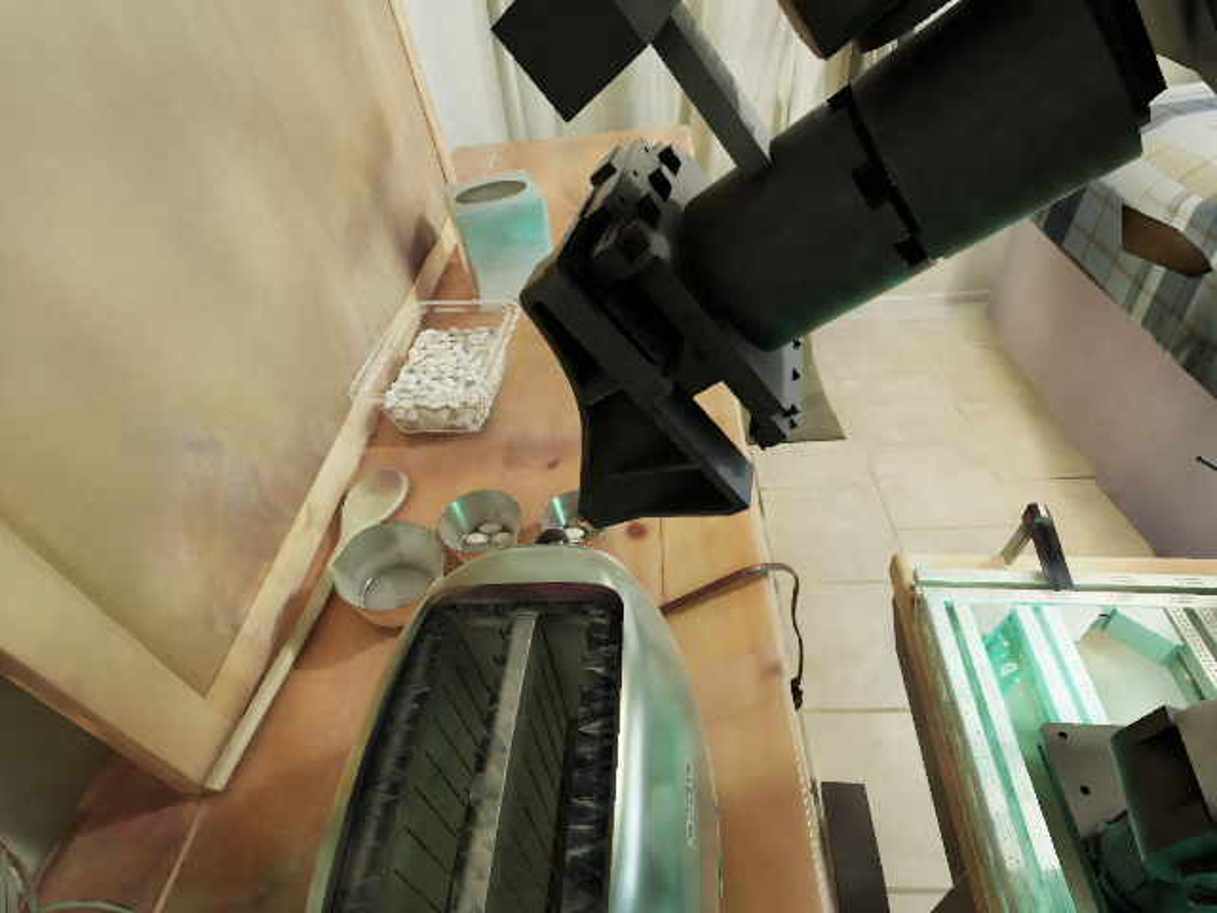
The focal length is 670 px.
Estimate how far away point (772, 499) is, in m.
1.775
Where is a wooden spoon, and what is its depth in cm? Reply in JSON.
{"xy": [358, 503], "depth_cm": 63.9}
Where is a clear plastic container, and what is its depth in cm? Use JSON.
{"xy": [445, 406], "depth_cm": 66.6}
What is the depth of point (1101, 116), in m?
0.149
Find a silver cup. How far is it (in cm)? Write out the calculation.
Position in the image: (405, 562)
Opposite edges: (355, 608), (422, 527)
Size in the image = sqrt((422 - 355)^2 + (608 - 527)^2) = 105 px
Physical size: about 8.2 cm
Depth = focal length * physical size / size in the image = 670 * 8.2 / 105 = 52.3 cm
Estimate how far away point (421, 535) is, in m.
0.553
